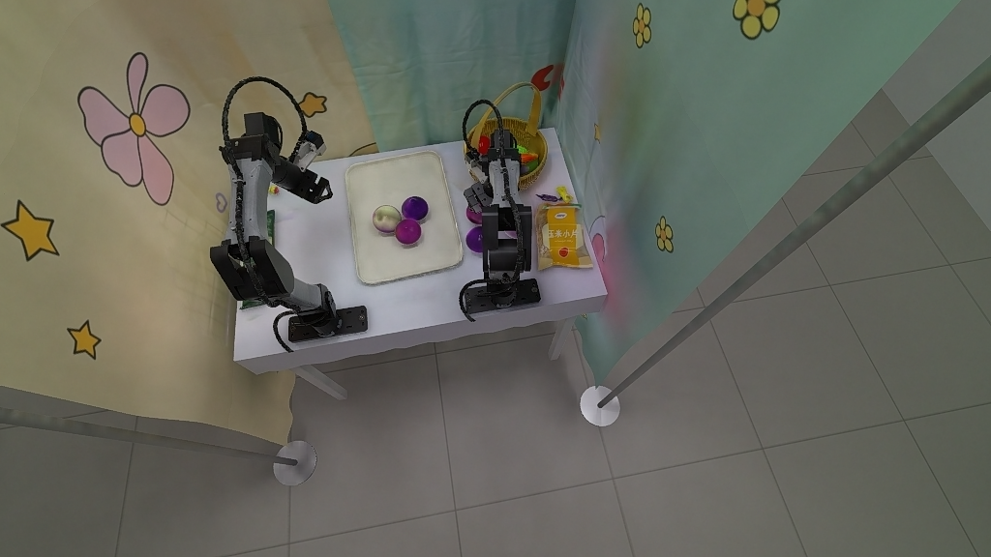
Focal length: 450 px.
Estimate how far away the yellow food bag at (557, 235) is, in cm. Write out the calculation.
Real size: about 12.9 cm
Endpoints: (537, 237), (583, 234)
Size in pixels = sqrt((583 - 537)^2 + (237 - 234)^2) = 46 px
Depth = focal length * real size / size in pixels = 450 * 12.9 / 46 = 126.2 cm
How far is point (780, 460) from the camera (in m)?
1.736
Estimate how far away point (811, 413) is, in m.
1.813
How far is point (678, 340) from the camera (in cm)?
102.2
